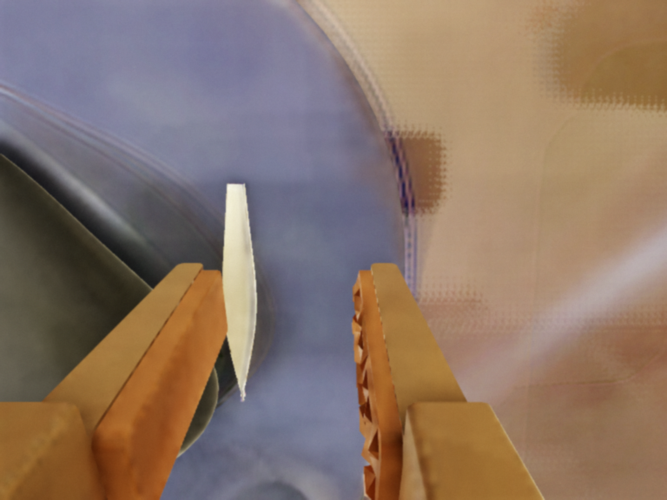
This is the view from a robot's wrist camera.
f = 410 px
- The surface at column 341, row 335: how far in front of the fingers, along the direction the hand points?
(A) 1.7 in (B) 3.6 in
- (A) 1.7 in
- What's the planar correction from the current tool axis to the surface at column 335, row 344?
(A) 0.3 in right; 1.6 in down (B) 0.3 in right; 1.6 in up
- (A) 0.3 in right; 1.6 in down
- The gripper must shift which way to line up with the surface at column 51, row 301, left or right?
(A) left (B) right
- (A) left
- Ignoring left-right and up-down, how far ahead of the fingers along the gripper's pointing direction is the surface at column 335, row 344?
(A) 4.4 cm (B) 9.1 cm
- (A) 4.4 cm
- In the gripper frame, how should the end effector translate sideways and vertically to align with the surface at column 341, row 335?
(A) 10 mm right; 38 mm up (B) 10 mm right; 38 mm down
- (B) 10 mm right; 38 mm down
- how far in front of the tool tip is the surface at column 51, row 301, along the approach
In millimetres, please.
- 20 mm
